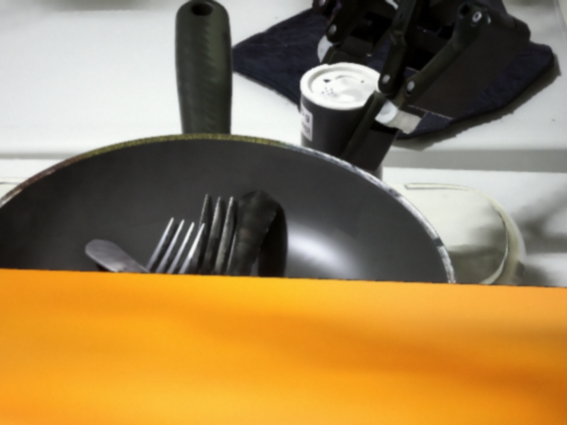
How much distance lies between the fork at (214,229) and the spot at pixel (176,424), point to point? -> Around 366 millimeters.
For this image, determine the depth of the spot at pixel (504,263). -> Around 962 millimeters.
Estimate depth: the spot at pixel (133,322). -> Around 448 millimeters.
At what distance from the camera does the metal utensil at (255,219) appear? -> Around 781 millimeters.
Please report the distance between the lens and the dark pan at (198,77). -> Around 866 millimeters.
